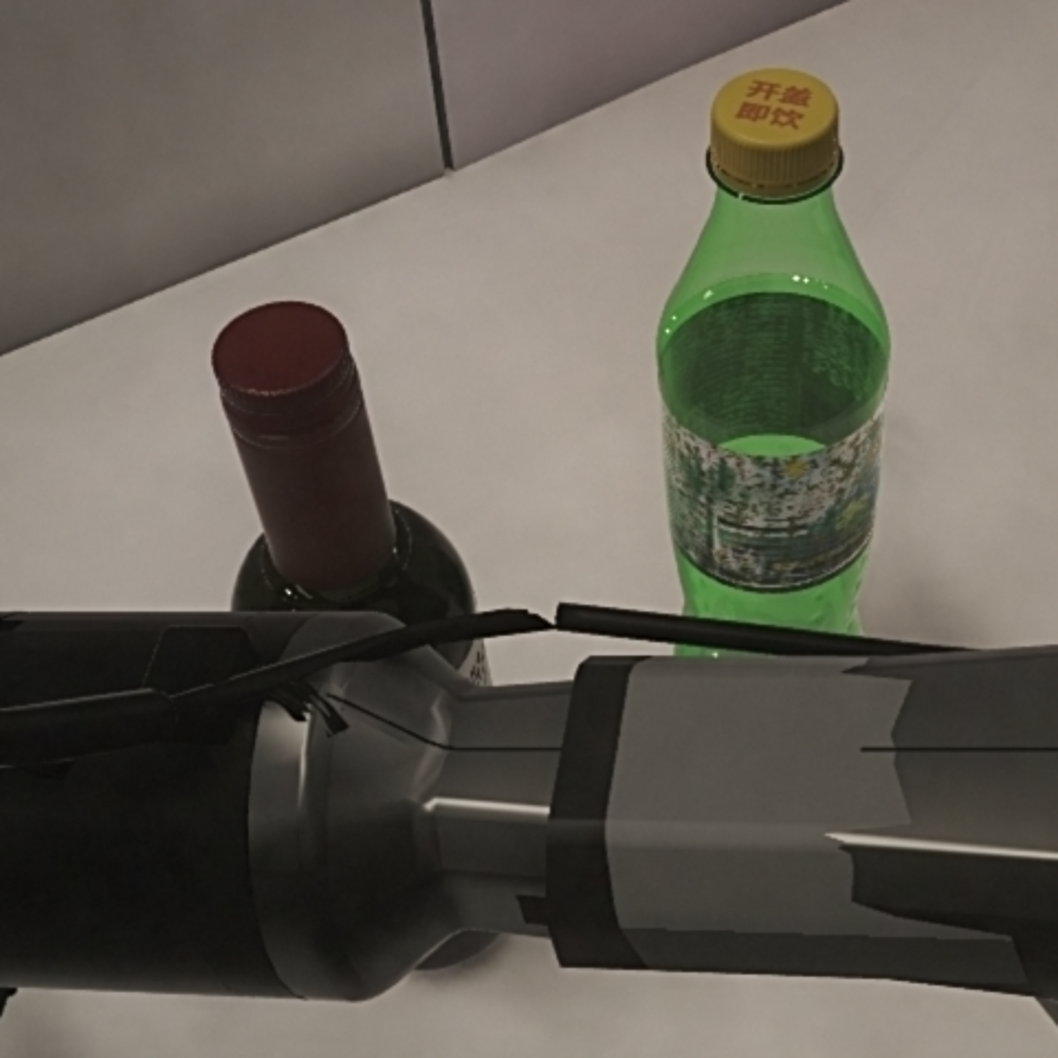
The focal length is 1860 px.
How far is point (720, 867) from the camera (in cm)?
24.4
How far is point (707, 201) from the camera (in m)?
0.778
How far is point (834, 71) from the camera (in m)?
0.830
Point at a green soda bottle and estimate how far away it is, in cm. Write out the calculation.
Location: (779, 348)
Edges: (657, 376), (885, 394)
Size in pixels = √((885 − 657)² + (394 − 376)²) = 229 px
Actual size ≈ 6.0 cm
Depth = focal length × actual size / size in pixels = 1860 × 6.0 / 229 = 48.7 cm
